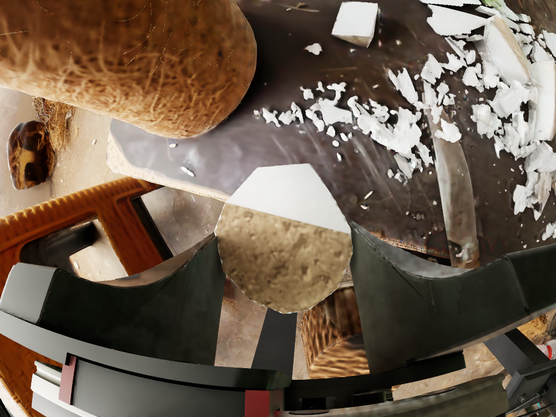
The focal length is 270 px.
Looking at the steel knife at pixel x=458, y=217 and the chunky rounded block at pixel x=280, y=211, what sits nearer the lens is the chunky rounded block.
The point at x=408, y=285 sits 6.7 cm from the camera.
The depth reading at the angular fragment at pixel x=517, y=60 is 12.5 cm.
